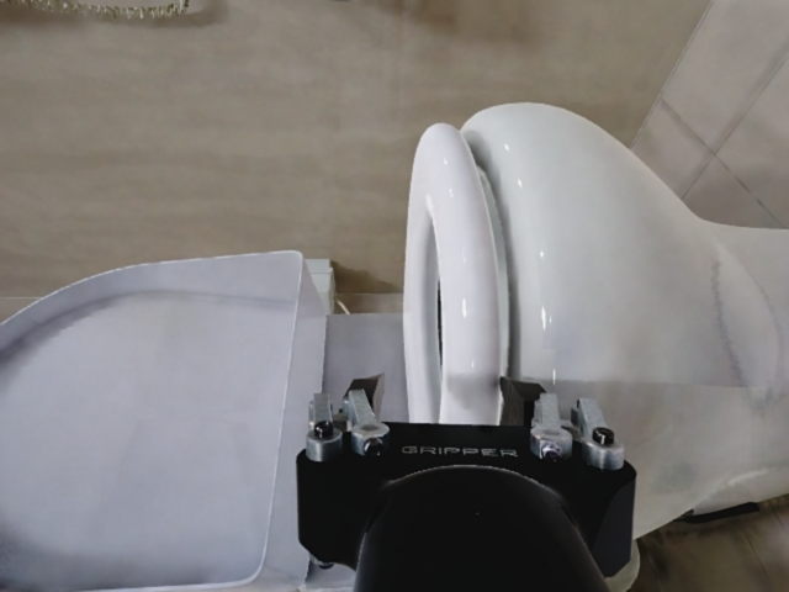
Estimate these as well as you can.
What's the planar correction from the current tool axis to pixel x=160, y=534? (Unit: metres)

0.305 left, 0.245 down

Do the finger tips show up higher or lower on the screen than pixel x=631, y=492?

higher

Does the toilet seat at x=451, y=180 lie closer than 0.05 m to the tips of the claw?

no

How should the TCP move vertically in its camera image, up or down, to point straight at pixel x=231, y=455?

down

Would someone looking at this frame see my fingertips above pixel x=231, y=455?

yes

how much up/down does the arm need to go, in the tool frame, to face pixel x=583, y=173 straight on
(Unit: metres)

0.116 up

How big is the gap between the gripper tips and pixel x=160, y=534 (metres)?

0.433

